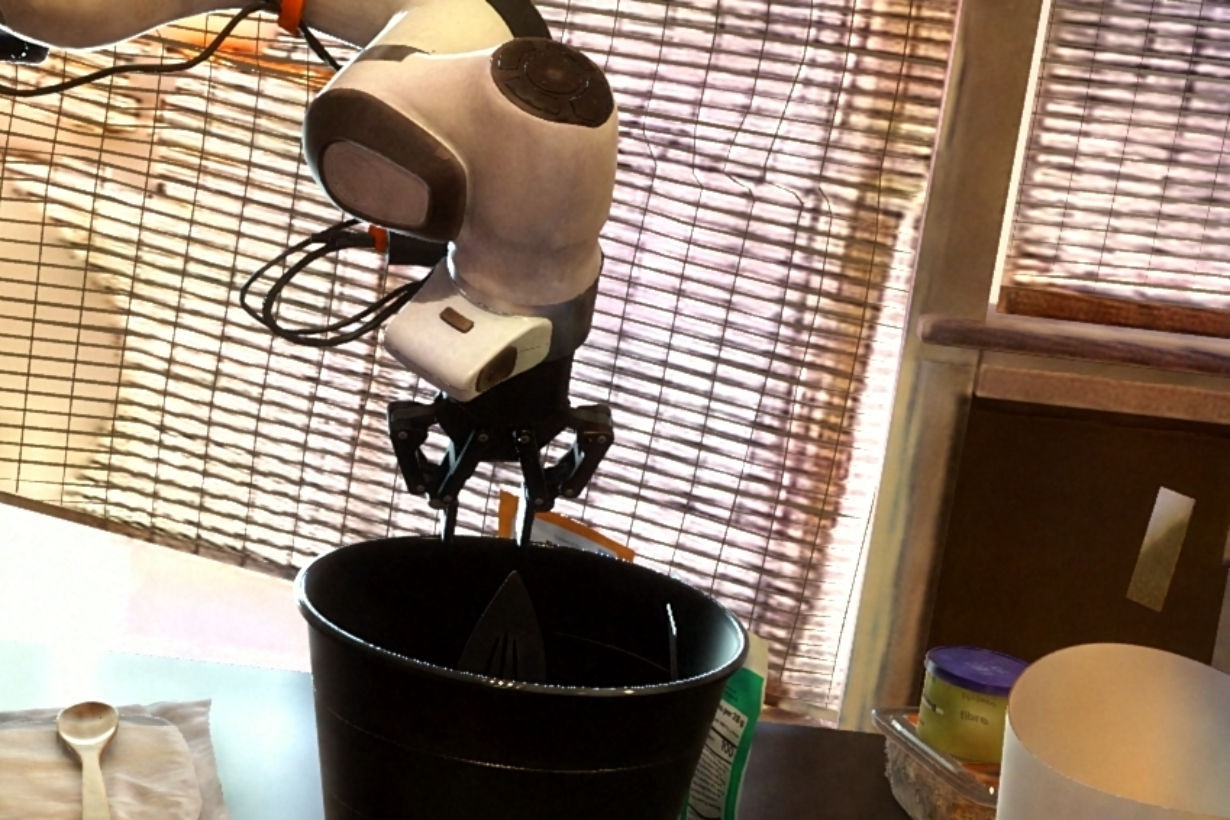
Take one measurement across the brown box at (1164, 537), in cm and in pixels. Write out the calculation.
True size ≈ 9.1 cm
Endpoints: (1143, 605), (1178, 494)
Size in the image = √((1178 - 1143)² + (605 - 494)²) = 116 px
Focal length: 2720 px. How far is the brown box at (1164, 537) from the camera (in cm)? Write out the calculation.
Distance from the camera = focal length · true size / size in the image = 2720 · 9.1 / 116 = 213.4 cm
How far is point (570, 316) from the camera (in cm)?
155.2
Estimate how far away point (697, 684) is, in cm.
157.6
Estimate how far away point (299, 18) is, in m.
1.619
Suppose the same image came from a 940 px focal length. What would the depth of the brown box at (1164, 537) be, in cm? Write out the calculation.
Distance from the camera = focal length · true size / size in the image = 940 · 9.1 / 116 = 73.7 cm
